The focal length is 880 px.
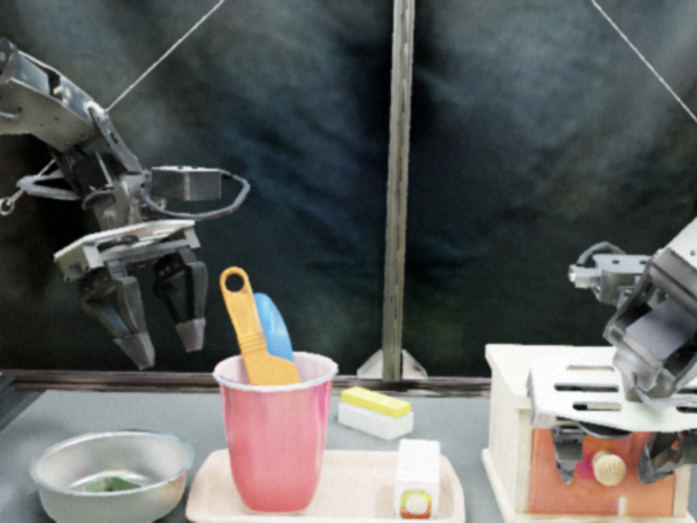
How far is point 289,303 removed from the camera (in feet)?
3.322

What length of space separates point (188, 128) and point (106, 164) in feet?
0.635

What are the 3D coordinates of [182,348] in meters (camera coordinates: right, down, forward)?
(-0.192, 0.100, 1.019)

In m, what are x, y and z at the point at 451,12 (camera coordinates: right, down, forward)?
(0.113, -0.273, 0.961)

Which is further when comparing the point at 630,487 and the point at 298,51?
the point at 298,51

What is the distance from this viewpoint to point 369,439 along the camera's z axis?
2.861 feet

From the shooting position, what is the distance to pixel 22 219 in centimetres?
99.0

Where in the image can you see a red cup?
(281, 476)

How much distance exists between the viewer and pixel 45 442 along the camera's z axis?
2.776 feet

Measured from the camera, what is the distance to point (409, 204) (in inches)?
39.21

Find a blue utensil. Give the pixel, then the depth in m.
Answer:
[266, 311], 0.749 m

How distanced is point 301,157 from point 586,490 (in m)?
0.483

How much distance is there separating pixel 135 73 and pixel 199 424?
1.264 feet

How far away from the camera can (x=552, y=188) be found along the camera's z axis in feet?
3.268

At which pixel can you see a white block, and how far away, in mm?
[423,464], 705 mm

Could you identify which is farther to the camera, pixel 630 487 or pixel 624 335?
pixel 630 487

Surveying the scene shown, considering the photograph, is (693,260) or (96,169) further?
(96,169)

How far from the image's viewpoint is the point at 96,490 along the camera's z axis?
714 millimetres

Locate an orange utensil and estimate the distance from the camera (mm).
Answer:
[283,369], 730 mm

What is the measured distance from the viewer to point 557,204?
999mm

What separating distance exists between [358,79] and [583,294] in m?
0.358
